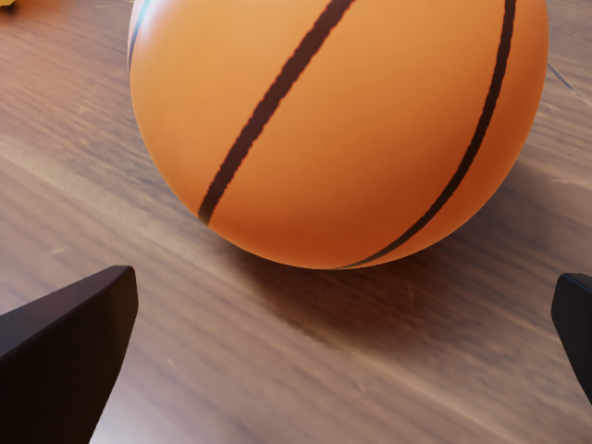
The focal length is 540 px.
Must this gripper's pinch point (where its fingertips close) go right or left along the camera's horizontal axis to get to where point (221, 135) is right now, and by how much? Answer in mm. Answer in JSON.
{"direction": "left", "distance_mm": 26}

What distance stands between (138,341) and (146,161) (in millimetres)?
80

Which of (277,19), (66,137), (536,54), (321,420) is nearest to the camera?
(277,19)

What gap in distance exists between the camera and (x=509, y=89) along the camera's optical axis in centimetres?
12.0

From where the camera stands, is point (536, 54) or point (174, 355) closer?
point (536, 54)

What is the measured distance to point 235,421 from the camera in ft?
0.511

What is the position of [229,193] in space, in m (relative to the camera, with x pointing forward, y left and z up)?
(0.125, 0.015, 0.007)

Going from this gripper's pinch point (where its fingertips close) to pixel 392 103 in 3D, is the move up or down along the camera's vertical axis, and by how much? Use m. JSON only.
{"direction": "up", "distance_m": 0.039}

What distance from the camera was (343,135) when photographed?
0.111 metres

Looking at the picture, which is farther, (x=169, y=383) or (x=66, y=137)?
(x=66, y=137)

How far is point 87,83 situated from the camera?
0.250 meters

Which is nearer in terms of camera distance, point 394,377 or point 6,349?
point 6,349

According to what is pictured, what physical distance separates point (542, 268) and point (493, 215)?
26 mm

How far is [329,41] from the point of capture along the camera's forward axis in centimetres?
10.5

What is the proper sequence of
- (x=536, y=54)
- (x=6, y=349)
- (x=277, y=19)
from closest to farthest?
(x=6, y=349) → (x=277, y=19) → (x=536, y=54)

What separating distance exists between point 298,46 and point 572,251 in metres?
0.136

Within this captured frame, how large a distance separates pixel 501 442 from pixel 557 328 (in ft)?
0.190

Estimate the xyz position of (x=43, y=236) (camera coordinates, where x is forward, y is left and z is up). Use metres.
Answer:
(0.197, 0.092, -0.005)

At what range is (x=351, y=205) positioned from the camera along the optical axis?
0.398 ft

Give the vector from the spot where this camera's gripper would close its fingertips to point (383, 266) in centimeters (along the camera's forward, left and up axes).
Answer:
(7.5, -2.0, -0.1)

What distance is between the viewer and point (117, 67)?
257 millimetres

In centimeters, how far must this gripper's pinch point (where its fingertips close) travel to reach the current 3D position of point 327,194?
2.2

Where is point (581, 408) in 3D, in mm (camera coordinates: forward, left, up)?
(157, -83, -54)

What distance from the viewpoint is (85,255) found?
19.1cm

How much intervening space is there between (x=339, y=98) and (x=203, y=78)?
0.097 feet

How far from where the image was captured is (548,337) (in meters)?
0.171
